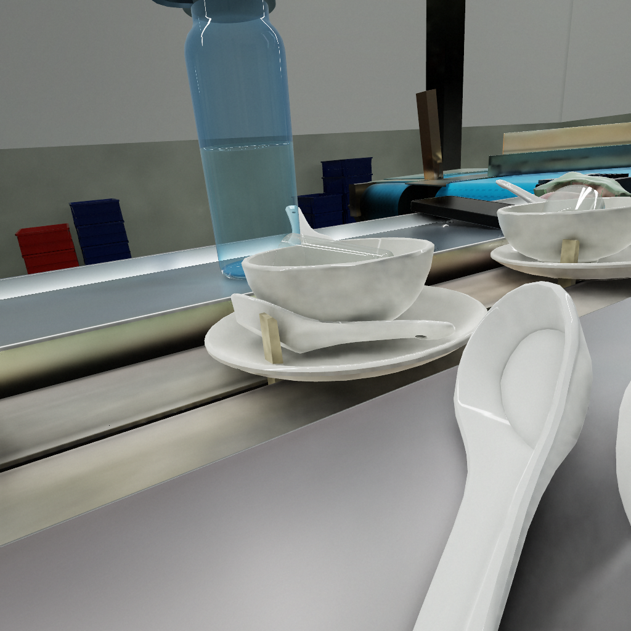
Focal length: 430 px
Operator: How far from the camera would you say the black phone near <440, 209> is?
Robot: 54.3 centimetres
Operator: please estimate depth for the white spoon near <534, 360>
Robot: 12.7 centimetres
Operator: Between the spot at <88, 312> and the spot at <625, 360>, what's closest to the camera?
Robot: the spot at <625, 360>
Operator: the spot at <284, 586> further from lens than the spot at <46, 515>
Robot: no
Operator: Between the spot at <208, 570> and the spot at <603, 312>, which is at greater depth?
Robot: the spot at <603, 312>
